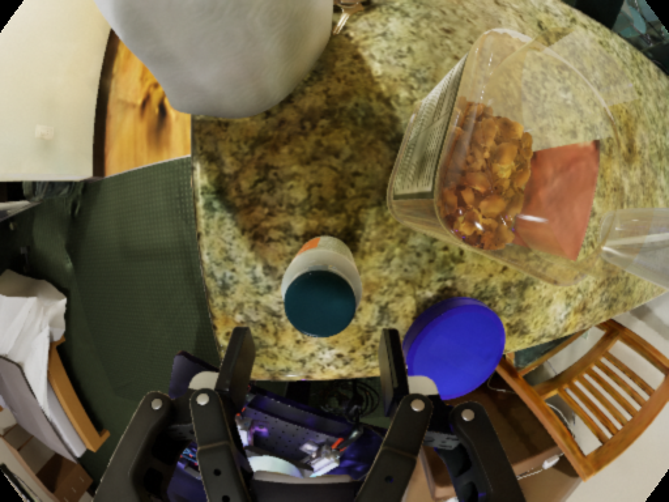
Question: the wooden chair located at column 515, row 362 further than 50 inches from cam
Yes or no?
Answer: no

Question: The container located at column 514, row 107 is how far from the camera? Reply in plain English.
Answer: Its depth is about 2.6 inches.

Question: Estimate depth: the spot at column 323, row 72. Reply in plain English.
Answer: 8.5 inches, roughly.

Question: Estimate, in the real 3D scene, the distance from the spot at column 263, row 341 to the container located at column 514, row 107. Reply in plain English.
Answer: My estimate is 10.6 inches.

